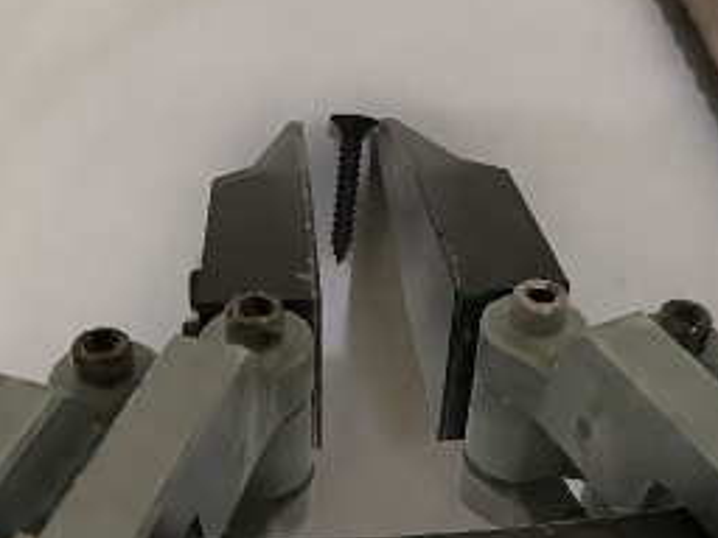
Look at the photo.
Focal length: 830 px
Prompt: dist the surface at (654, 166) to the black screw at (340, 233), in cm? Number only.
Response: 5.8

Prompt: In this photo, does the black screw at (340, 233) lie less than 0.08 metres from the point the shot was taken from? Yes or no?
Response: no

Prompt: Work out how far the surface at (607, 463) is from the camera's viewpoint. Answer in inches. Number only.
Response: 2.4

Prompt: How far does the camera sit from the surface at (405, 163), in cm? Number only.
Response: 10.8

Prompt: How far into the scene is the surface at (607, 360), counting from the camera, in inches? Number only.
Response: 2.3

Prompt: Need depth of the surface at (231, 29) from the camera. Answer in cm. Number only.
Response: 13.7

